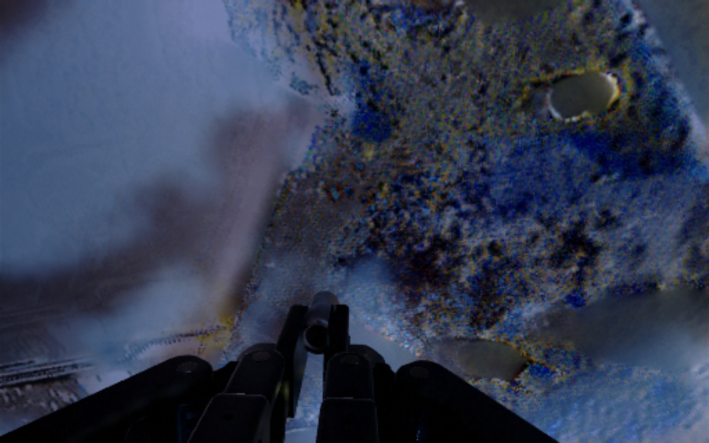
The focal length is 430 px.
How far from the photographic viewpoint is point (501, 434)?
9.0 cm

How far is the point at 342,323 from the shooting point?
14.4cm

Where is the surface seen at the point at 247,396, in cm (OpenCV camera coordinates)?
(-2.4, 3.8, 9.5)

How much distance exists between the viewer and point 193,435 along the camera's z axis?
0.083m

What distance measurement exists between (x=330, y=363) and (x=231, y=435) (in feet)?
0.125

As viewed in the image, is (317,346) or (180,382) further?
(317,346)

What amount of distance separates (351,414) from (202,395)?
1.69 inches

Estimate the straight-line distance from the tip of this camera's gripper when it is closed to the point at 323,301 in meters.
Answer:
0.011

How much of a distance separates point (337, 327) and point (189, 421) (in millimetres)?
51

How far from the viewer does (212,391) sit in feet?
0.368

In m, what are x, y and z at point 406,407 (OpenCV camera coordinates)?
(0.013, 0.046, 0.108)

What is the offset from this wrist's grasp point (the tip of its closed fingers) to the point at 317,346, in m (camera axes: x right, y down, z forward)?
(0.000, 0.003, -0.012)

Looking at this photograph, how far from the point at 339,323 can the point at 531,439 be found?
70 mm

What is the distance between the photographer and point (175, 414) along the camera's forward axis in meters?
0.109

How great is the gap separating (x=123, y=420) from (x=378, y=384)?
0.061 metres

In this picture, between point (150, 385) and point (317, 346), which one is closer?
point (150, 385)

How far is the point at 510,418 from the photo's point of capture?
95mm

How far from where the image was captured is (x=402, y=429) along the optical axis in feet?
0.359

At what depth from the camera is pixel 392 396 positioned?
11.1 cm

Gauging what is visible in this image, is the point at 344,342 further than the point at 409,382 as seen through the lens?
Yes

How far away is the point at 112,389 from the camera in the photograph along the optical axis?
10.2cm

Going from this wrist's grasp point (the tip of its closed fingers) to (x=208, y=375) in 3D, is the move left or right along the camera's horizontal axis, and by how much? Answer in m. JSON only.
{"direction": "left", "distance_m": 0.024}

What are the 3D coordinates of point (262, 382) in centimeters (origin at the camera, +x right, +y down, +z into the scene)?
(-2.3, 4.0, 10.7)
